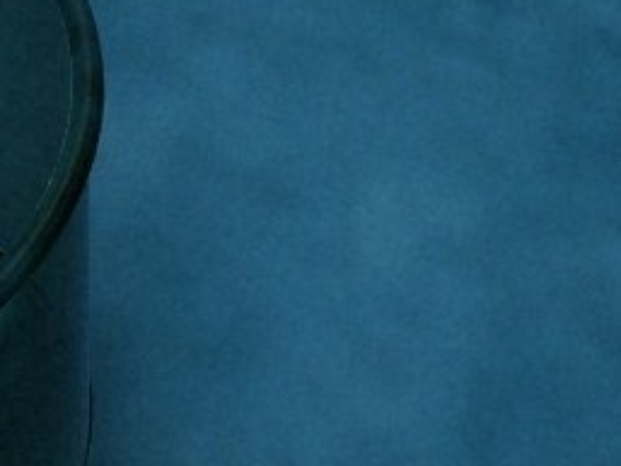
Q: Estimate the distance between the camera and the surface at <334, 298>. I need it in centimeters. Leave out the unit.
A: 24.0
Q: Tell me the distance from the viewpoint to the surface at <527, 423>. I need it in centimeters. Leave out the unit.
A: 23.1
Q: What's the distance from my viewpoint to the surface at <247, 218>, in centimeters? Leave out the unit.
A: 24.7
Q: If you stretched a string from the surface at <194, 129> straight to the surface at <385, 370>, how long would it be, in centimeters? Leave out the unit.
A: 6.3
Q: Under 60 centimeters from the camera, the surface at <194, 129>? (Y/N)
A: Y.
